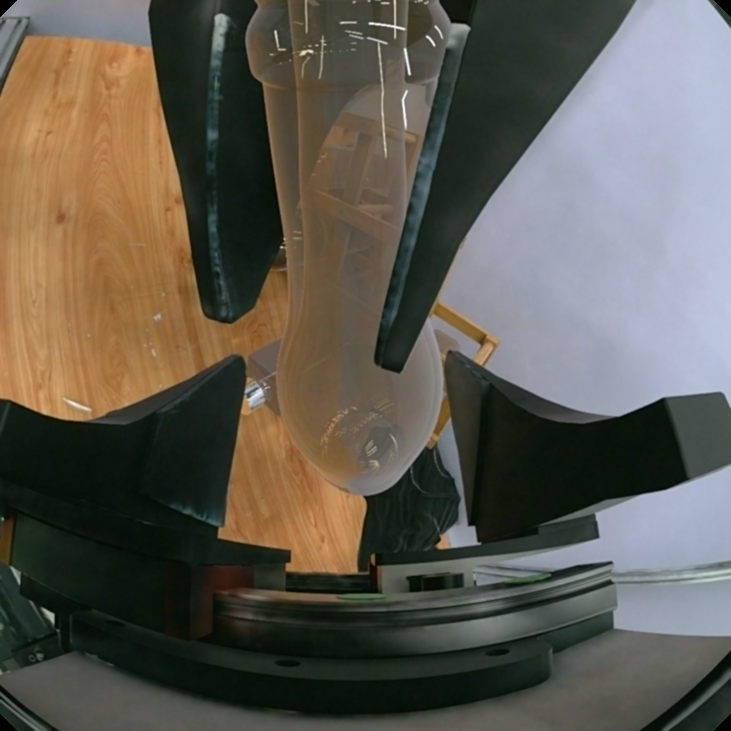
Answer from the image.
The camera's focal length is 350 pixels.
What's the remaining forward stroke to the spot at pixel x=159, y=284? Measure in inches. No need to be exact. 7 inches.
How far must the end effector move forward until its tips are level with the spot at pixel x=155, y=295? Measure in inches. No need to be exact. 7 inches.
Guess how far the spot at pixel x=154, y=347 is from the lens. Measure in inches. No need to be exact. 13 inches.
